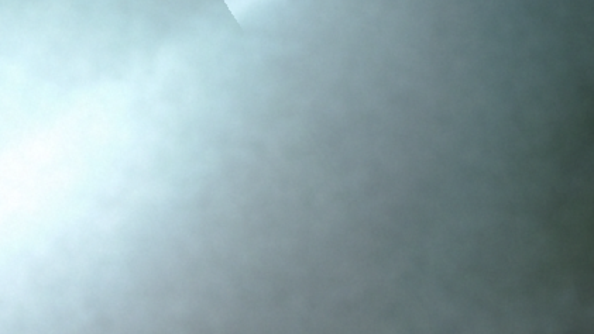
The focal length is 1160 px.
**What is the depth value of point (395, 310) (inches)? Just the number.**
8.3

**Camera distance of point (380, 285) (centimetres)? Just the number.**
21.1

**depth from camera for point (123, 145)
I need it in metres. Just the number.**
0.205

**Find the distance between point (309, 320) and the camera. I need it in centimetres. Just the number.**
20.8

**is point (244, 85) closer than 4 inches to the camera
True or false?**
false

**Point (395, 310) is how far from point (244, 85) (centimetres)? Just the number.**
4.9

